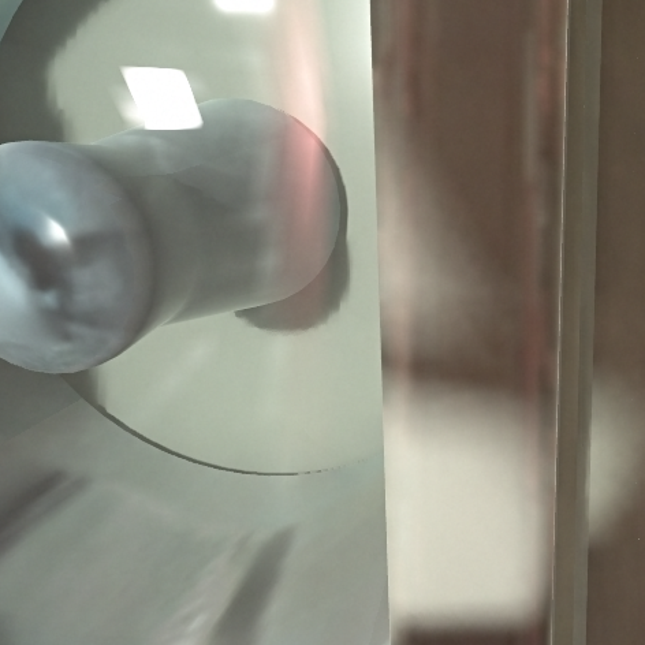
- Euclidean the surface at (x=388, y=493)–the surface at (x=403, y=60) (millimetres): 38
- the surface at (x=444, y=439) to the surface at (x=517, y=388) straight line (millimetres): 8
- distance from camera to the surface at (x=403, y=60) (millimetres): 47
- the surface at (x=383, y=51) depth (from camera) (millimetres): 48
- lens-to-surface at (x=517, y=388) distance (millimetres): 53
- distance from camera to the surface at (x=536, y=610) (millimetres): 59
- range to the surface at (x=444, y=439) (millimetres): 55
